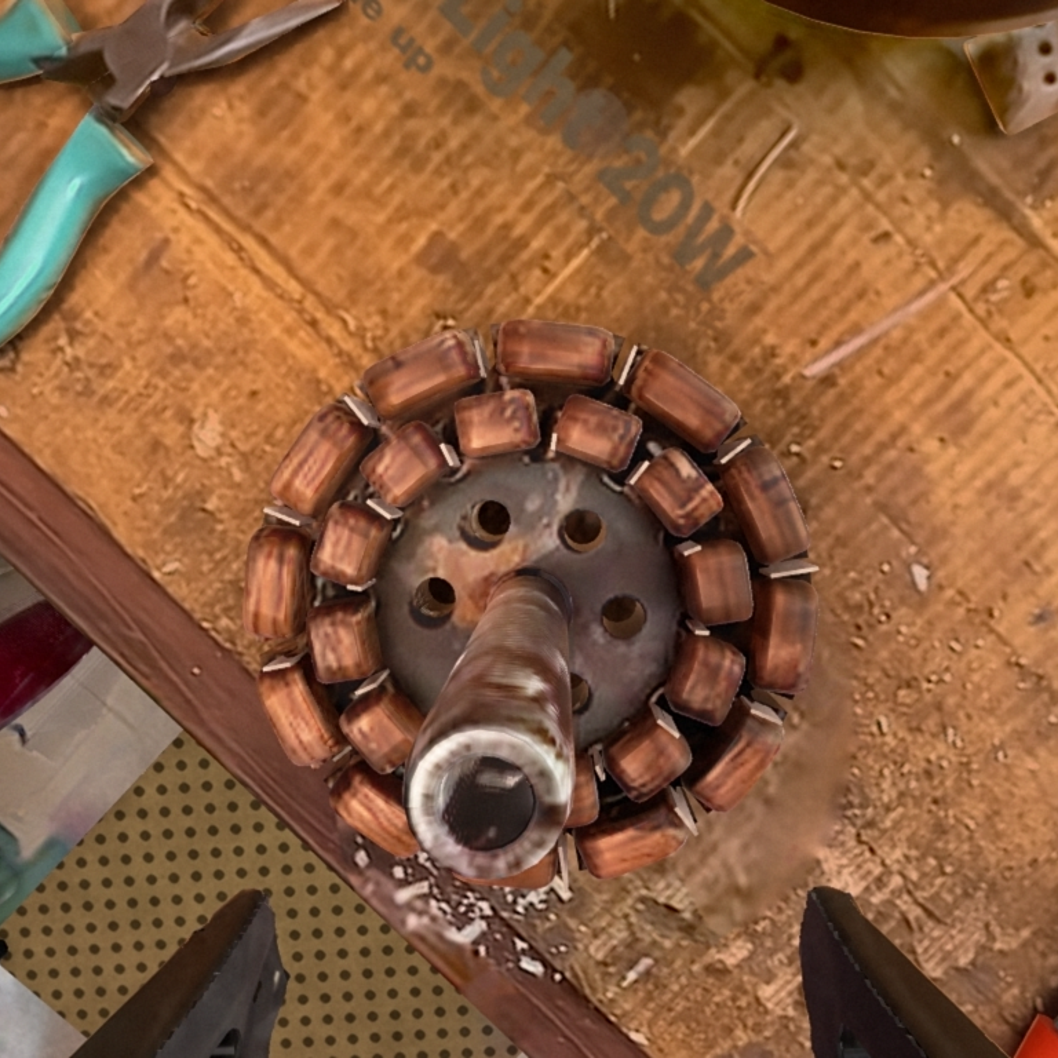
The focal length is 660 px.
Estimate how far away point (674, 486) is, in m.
0.138
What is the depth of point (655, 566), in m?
0.151
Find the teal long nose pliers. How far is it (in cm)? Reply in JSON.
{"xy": [64, 222], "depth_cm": 18.3}
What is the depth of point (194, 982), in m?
0.070
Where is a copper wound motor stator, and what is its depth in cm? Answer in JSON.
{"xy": [474, 792], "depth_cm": 7.1}
